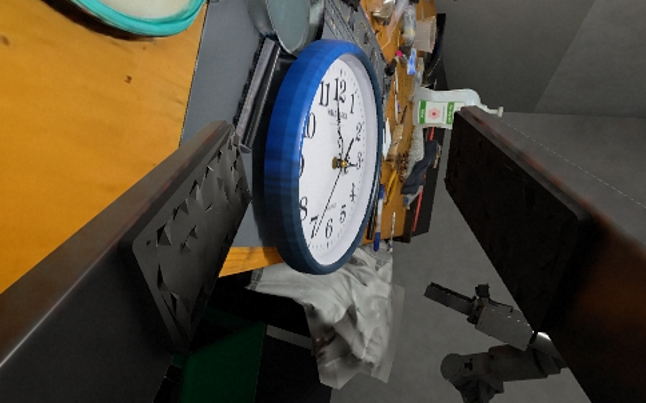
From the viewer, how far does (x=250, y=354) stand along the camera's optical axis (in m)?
0.98

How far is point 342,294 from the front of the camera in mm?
822

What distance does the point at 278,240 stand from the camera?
0.30 m

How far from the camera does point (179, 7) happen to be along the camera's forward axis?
0.20 m

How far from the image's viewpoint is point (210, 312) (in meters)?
1.09

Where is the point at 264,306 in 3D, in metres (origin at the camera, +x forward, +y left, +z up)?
(1.120, 0.188, -0.350)

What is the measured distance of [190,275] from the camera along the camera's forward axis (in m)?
0.06

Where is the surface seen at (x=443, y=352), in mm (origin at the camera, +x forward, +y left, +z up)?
(1703, -642, -802)

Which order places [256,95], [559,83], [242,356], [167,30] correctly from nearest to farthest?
[167,30]
[256,95]
[242,356]
[559,83]

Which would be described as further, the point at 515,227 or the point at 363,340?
the point at 363,340

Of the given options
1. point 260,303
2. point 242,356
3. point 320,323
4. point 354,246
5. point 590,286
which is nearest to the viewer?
point 590,286

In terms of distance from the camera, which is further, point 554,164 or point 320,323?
point 320,323

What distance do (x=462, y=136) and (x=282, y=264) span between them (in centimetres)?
80.2

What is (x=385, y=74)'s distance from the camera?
567 mm

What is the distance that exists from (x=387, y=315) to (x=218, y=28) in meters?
0.81

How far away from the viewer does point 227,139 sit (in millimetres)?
81

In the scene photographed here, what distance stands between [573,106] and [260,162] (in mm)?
1647

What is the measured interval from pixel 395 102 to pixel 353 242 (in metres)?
0.34

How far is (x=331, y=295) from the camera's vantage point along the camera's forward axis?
0.82 m

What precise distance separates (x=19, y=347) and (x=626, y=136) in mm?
1994

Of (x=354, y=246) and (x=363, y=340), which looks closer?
(x=354, y=246)

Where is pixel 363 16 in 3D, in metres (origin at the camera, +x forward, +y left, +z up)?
(0.454, -0.056, 0.244)

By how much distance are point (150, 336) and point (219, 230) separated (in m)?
0.03
